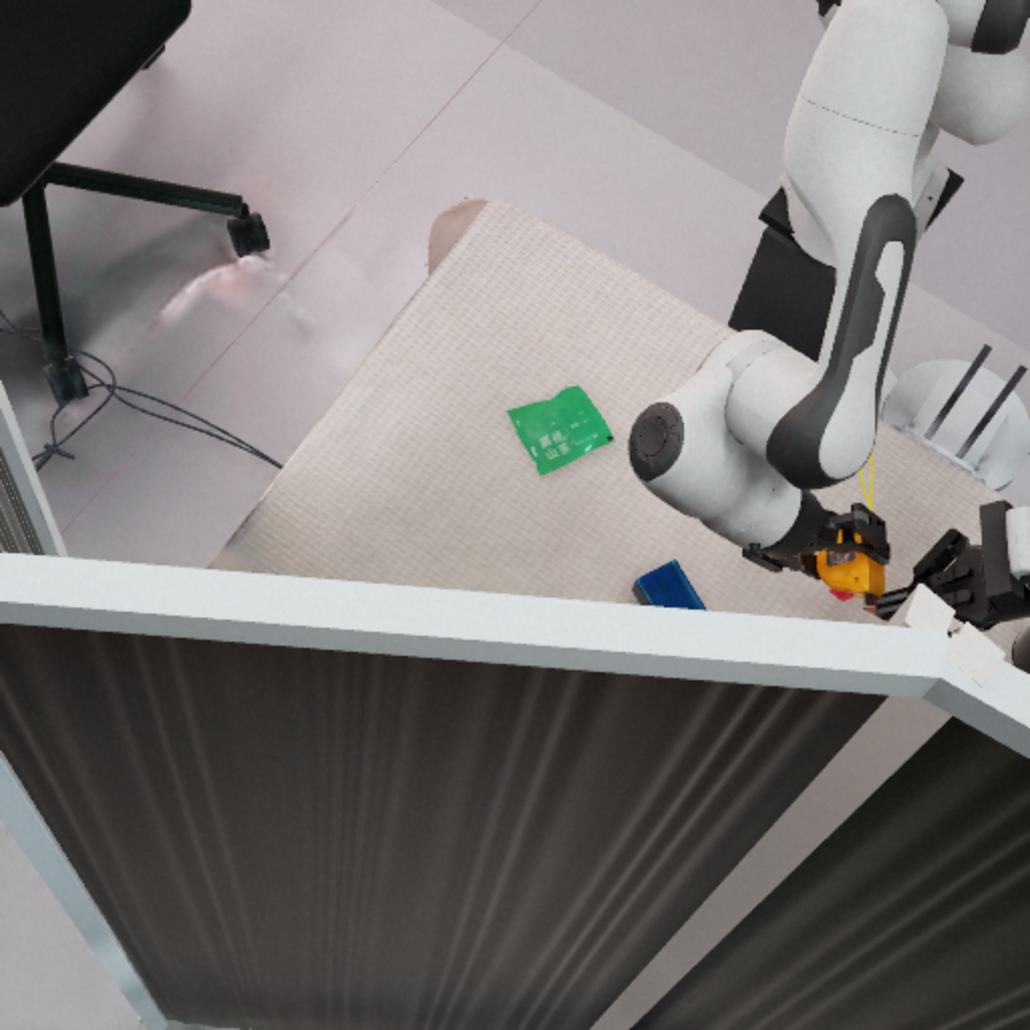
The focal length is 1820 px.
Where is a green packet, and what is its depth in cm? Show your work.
Position in the image: (566, 429)
Edges: (523, 445), (596, 408)
Size in the image = √((596 − 523)² + (445 − 408)²) = 82 px
Physical size ≈ 9.7 cm
Distance from the camera = focal length × physical size ÷ size in the image = 1820 × 9.7 ÷ 82 = 215.3 cm
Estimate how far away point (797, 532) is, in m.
1.715
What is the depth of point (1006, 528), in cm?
163.4
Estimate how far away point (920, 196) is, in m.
2.219
